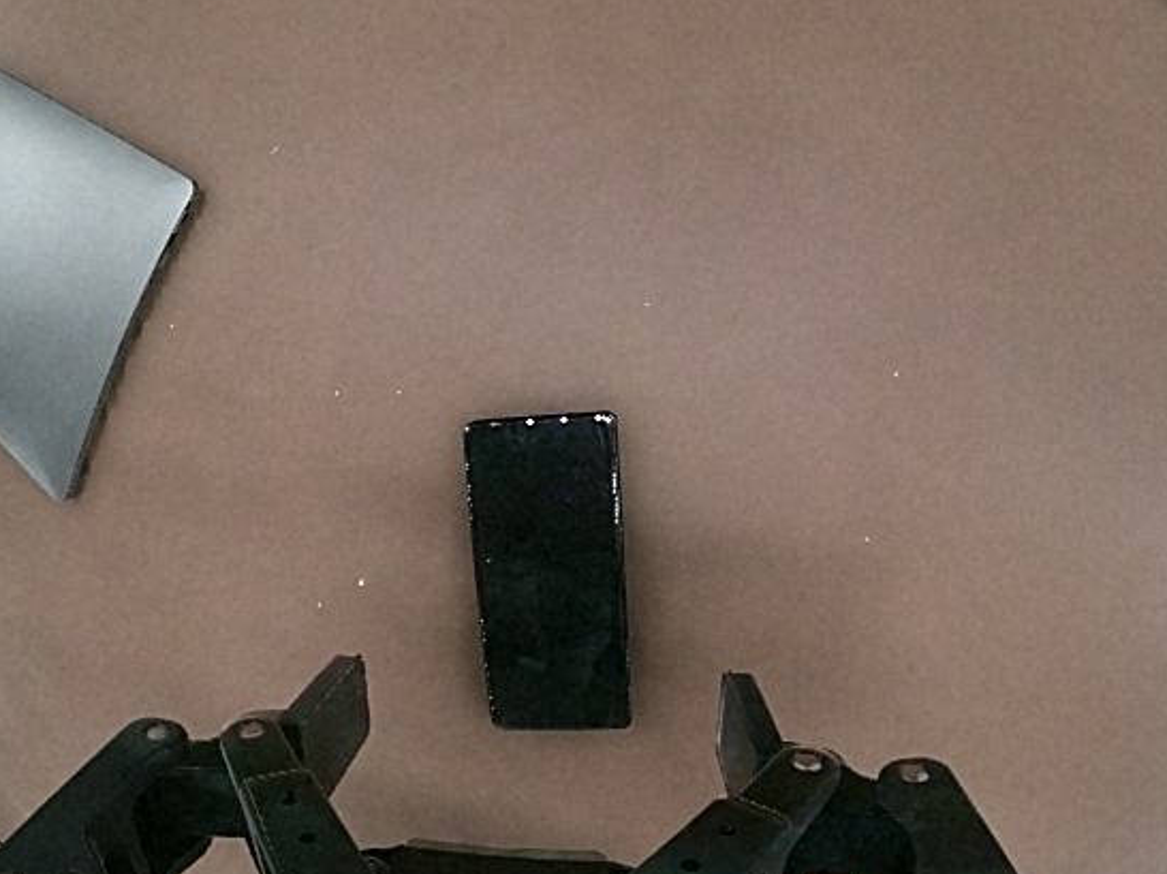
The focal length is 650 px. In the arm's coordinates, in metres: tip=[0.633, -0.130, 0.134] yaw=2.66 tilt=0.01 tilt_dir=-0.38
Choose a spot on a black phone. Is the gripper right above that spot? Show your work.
Black phone: pixel (541, 599)
Going straight down, the gripper lands at: (577, 551)
Gap right in the picture ≈ -0.017 m
Gap up in the picture ≈ -0.024 m
Picture right, in the arm's axes = (cos(yaw), sin(yaw)) = (cos(2.66), sin(2.66)) = (-0.886, 0.463)
Picture up, in the arm's axes = (-sin(yaw), cos(yaw)) = (-0.463, -0.886)
Move = gap right * picture right + gap up * picture up = -0.017 * (-0.886, 0.463) + (-0.024) * (-0.463, -0.886) = (0.026, 0.013) m
Goal = tip + move = (0.633, -0.130) + (0.026, 0.013) = (0.659, -0.117) m
Distance to move = sqrt(0.026^2 + 0.013^2) = 0.029 m
Lined up (within 0.02 m)? 0.029 >= 0.02, so no
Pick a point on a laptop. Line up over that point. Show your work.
Laptop: pixel (7, 287)
Going straight down, the gripper lands at: (577, 551)
Gap right in the picture ≈ -0.370 m
Gap up in the picture ≈ 0.152 m
Picture right, in the arm's axes = (cos(yaw), sin(yaw)) = (cos(2.66), sin(2.66)) = (-0.886, 0.463)
Picture up, in the arm's axes = (-sin(yaw), cos(yaw)) = (-0.463, -0.886)
Move = gap right * picture right + gap up * picture up = -0.370 * (-0.886, 0.463) + 0.152 * (-0.463, -0.886) = (0.257, -0.306) m
Goal = tip + move = (0.633, -0.130) + (0.257, -0.306) = (0.890, -0.436) m
Distance to move = sqrt(0.257^2 + (-0.306)^2) = 0.400 m
Lined up to begin with (within 0.02 m)? 0.400 >= 0.02, so no
